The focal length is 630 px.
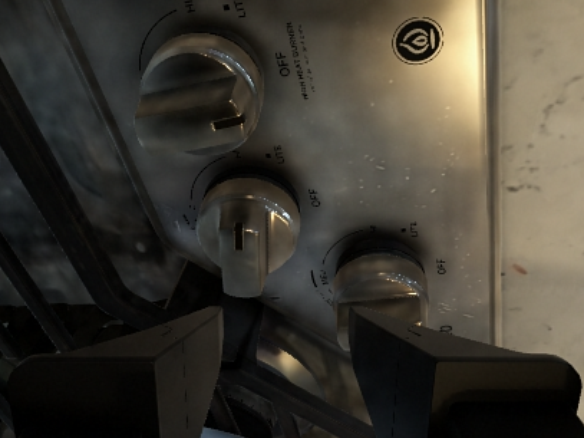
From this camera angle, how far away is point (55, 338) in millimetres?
309

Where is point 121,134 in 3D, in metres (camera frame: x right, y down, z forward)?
(-0.070, -0.034, 0.256)

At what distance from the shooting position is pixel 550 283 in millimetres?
299

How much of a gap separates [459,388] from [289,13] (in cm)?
14.5

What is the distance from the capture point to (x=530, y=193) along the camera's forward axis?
26.8 cm

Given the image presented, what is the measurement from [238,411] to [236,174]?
0.614 feet

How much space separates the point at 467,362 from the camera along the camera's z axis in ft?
0.395

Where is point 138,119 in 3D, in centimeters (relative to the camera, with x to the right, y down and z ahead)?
(-5.0, -3.2, 20.5)

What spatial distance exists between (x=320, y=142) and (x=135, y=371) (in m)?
0.151

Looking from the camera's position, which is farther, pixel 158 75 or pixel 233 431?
pixel 233 431

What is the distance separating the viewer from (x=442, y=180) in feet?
0.850

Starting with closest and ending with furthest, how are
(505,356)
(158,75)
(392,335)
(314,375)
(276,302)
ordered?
(505,356), (392,335), (158,75), (276,302), (314,375)

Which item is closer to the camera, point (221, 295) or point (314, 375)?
point (221, 295)

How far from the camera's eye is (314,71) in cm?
23.2

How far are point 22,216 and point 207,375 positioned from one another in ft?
0.750

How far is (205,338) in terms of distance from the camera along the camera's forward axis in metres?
0.162

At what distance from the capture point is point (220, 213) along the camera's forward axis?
0.810 feet
